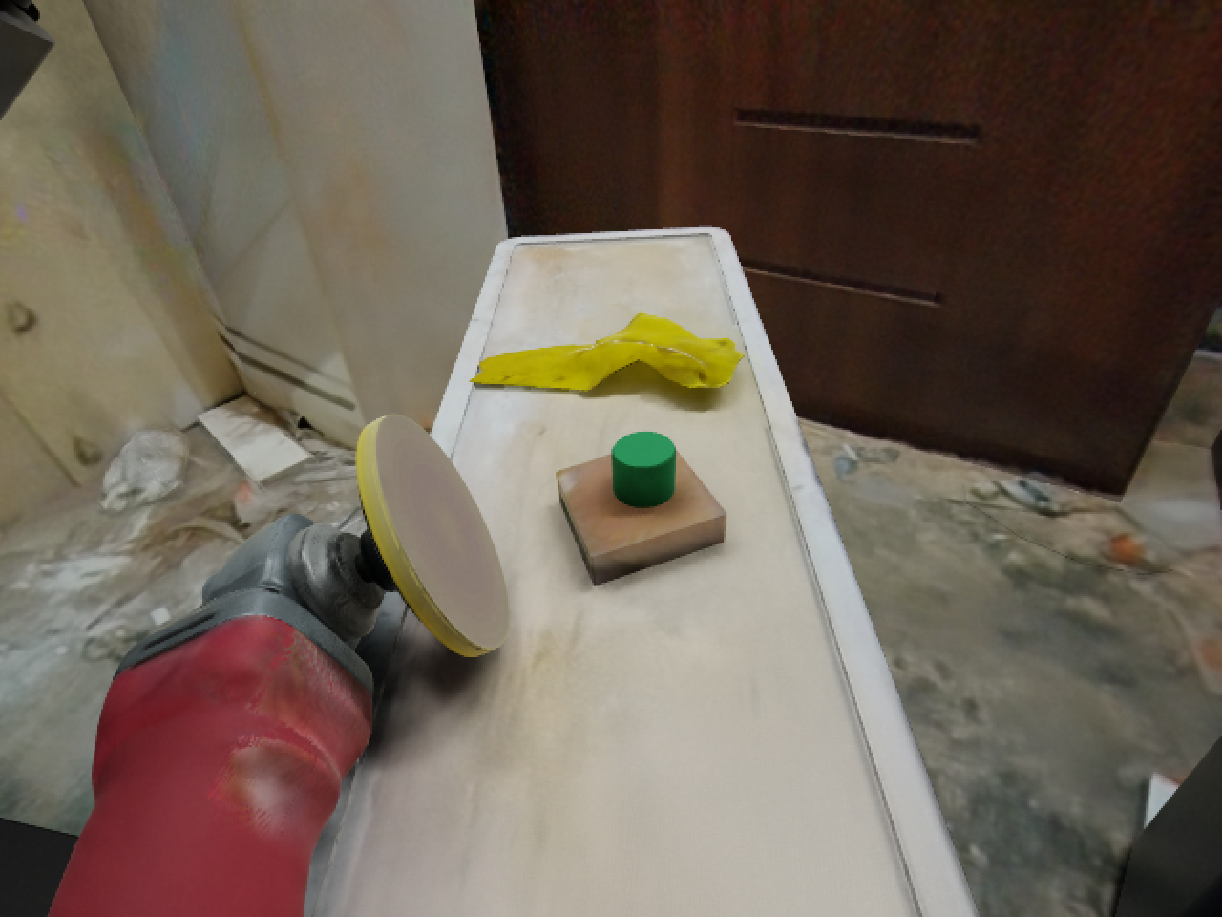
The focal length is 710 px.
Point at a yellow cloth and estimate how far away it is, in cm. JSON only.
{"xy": [709, 369], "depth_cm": 42.6}
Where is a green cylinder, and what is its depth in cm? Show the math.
Position in the image: (640, 486)
Edges: (643, 431), (643, 507)
Span in the image = 507 - 431 = 76 px
Real span ≈ 3.5 cm
Distance = focal length · real span / span in the image = 710 · 3.5 / 76 = 32.7 cm
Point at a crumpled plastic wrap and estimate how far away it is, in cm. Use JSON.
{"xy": [130, 484], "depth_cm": 149.5}
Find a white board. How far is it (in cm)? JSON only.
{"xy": [251, 444], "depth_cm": 158.9}
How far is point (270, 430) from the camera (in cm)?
162.8
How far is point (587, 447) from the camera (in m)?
0.397
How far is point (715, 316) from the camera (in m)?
0.517
